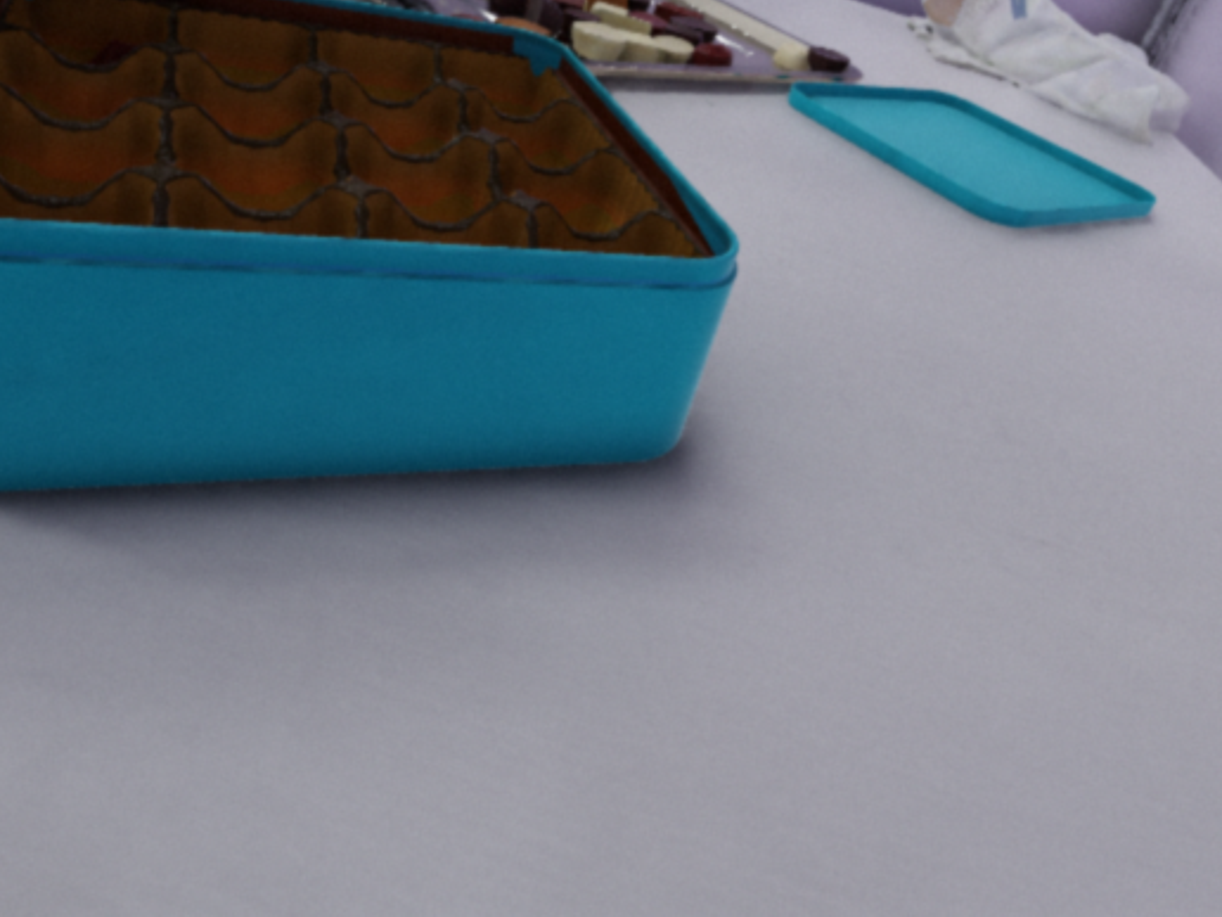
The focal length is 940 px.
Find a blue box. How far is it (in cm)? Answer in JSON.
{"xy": [552, 351], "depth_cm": 21.9}
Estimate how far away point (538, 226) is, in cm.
24.5
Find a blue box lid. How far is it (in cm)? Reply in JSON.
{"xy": [988, 145], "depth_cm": 63.9}
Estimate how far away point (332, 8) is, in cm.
32.9
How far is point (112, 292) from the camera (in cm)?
17.4
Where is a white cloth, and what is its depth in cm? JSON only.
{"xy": [995, 24], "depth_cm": 91.8}
